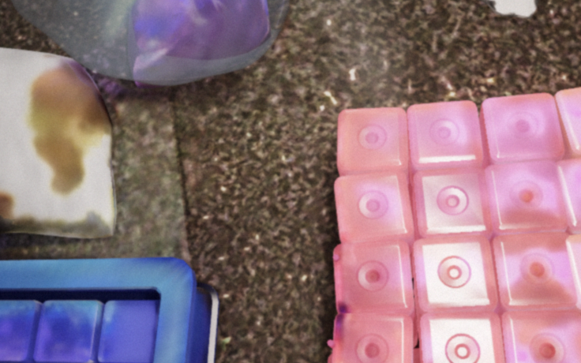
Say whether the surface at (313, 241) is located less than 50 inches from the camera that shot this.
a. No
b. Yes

b.

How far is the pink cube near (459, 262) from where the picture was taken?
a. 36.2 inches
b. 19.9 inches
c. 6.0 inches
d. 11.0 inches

b.

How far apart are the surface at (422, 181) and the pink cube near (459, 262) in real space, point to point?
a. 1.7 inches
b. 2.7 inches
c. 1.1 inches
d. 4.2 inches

b.

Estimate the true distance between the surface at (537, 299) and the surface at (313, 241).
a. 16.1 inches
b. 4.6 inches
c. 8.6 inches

c.

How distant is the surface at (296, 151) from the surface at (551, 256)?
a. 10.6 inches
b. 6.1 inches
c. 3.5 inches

a.

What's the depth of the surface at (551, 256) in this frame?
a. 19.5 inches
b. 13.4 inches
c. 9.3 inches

a.

